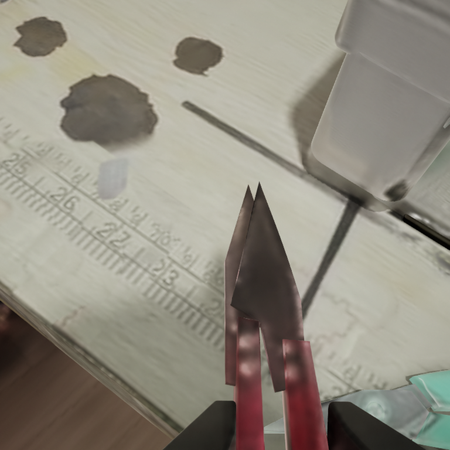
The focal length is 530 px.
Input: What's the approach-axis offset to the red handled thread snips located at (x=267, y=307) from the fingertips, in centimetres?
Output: 1.5 centimetres
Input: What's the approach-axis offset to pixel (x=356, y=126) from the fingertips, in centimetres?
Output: 9.4 centimetres
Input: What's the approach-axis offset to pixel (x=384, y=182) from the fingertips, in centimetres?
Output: 10.3 centimetres
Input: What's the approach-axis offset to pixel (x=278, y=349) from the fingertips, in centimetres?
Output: 0.9 centimetres
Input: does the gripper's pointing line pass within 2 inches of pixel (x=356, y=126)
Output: No
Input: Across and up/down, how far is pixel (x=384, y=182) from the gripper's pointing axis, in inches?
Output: Right: 1.9 inches / up: 1.5 inches
